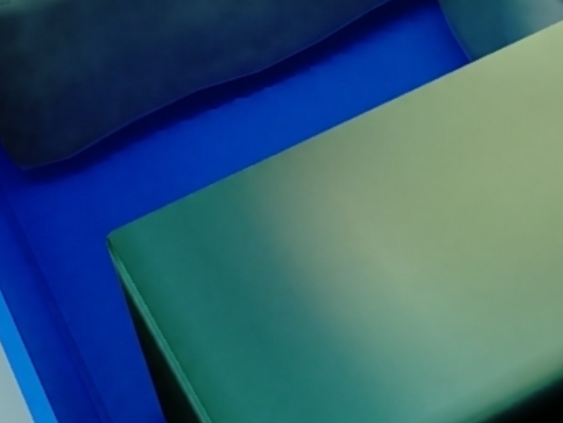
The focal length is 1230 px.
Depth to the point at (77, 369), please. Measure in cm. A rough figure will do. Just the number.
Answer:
27
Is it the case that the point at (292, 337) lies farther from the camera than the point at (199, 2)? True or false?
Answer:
false
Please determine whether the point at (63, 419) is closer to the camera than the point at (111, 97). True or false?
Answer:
true
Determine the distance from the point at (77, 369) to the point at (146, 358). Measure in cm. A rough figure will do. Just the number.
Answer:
4
